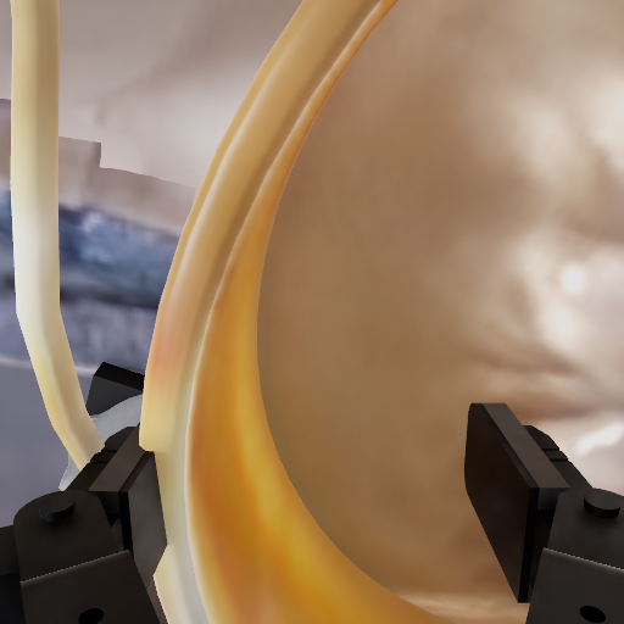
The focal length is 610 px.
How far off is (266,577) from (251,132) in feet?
0.435

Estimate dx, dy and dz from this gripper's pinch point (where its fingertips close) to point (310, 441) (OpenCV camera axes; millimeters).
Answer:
(-4, 13, 66)

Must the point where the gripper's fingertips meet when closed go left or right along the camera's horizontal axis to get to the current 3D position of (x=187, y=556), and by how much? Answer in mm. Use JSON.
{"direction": "left", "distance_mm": 29}

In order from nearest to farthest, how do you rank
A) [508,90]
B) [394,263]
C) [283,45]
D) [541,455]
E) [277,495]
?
[283,45], [541,455], [508,90], [394,263], [277,495]

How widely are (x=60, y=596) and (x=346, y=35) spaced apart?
0.076 metres

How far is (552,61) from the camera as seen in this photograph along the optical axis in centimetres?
14.8

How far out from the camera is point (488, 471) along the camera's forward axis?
120mm

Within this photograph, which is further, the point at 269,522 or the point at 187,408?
the point at 269,522

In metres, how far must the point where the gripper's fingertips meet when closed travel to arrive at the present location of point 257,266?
0.054

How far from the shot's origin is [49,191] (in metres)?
0.083

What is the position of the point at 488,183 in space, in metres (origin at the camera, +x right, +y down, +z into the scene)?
(0.046, -0.034, 0.160)

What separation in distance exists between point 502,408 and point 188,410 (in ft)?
0.211

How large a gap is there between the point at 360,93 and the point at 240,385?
8.4 centimetres

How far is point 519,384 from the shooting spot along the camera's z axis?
0.602 ft

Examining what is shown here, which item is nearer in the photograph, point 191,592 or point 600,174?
point 191,592

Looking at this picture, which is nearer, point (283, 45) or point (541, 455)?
point (283, 45)

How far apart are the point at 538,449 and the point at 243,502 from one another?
0.086 meters

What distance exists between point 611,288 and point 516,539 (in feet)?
0.292

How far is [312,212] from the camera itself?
0.171 meters

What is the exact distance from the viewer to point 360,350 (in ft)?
0.602

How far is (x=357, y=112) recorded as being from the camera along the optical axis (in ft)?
0.524

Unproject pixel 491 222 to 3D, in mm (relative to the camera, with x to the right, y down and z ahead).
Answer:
(48, -24, 164)

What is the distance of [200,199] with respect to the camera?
0.091 meters

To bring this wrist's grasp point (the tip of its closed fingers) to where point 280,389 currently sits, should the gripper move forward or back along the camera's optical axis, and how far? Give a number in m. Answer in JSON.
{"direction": "forward", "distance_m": 0.059}

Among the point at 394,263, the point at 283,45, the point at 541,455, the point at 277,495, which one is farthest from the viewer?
the point at 277,495

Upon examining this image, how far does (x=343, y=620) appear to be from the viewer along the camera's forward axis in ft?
0.669

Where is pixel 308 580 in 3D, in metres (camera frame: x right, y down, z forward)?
(-0.001, 0.087, 0.198)
